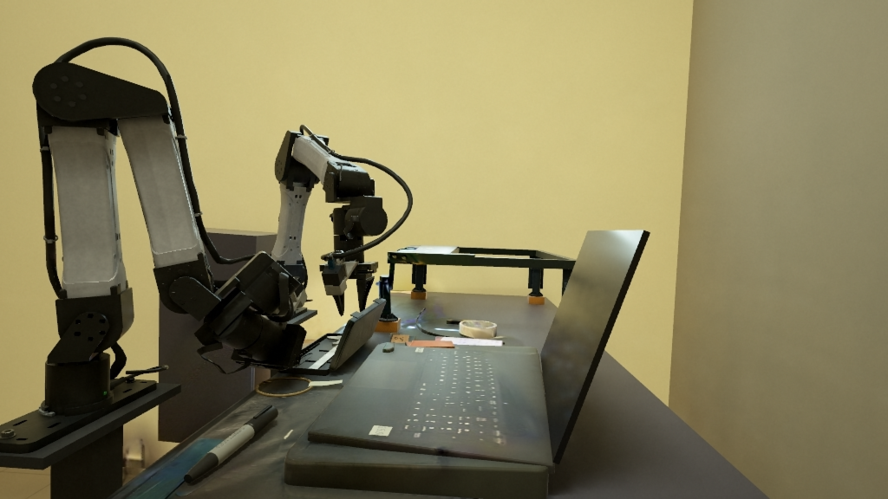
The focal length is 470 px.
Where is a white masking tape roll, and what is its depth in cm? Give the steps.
Position in the image: (487, 333)
Endpoints: (459, 329), (496, 329)
Size in the image = 496 - 459 = 37 px
Real size ≈ 8.6 cm
Depth = focal length · real size / size in the image = 470 · 8.6 / 37 = 109.2 cm
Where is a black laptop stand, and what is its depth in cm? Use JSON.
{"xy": [355, 465], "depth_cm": 44.1}
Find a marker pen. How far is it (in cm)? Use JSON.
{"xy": [225, 448], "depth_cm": 48.2}
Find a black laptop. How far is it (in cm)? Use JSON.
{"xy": [459, 416], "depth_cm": 53.8}
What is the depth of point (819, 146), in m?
1.057
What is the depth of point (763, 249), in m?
1.244
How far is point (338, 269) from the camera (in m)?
0.811
